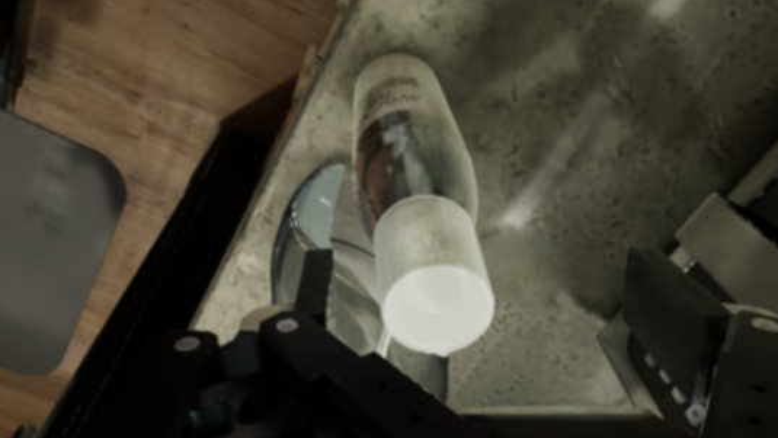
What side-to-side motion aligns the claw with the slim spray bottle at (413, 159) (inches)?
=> Left by 0.5 inches.
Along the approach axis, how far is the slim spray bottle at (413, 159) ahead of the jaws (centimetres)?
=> 5.3 centimetres.
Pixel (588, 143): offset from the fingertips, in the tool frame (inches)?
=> Right by 4.4 inches / down by 0.5 inches / forward by 8.3 inches.
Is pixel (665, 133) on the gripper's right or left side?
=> Right.
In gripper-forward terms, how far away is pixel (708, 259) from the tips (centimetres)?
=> 11.8 centimetres.
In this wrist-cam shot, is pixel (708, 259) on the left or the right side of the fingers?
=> Right.
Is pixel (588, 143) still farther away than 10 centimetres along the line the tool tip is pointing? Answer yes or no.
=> Yes.
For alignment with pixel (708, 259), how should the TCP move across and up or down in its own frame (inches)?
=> Right by 5.6 inches / down by 2.0 inches.
